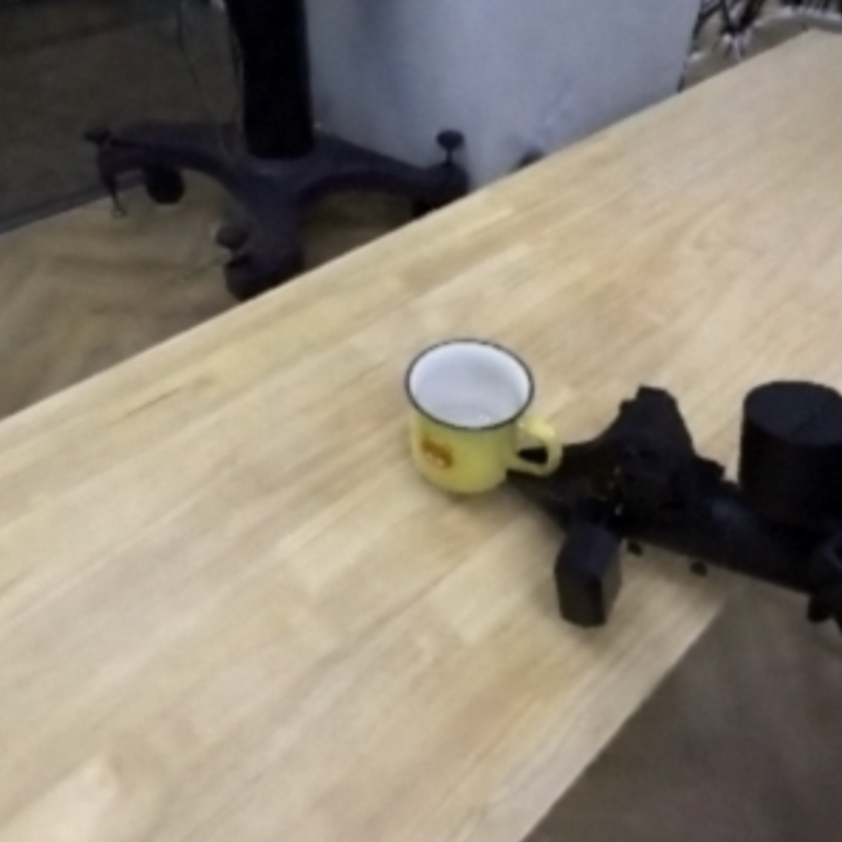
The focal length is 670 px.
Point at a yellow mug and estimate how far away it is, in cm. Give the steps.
Location: (478, 445)
Endpoints: (463, 339), (495, 485)
Apparent size = sqrt((495 - 463)^2 + (485 - 339)^2) = 149 px
Actual size: about 11.7 cm
Depth = focal length * actual size / apparent size = 670 * 11.7 / 149 = 52.6 cm
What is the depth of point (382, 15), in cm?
200.4
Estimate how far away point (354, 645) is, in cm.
45.0
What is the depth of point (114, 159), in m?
2.070
